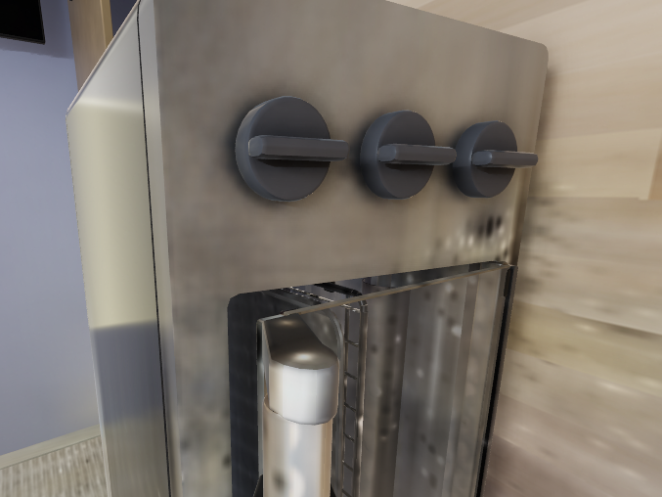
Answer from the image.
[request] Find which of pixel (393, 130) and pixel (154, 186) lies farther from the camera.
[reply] Pixel (393, 130)
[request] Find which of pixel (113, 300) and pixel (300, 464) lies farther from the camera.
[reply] Pixel (113, 300)
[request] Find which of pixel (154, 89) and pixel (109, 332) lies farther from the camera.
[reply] Pixel (109, 332)
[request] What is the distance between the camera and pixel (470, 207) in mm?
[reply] 220 millimeters
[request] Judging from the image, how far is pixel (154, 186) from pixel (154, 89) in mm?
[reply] 31 millimeters
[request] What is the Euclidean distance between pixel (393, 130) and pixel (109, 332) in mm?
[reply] 220 millimeters
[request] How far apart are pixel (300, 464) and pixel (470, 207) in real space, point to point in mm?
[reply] 164 millimeters
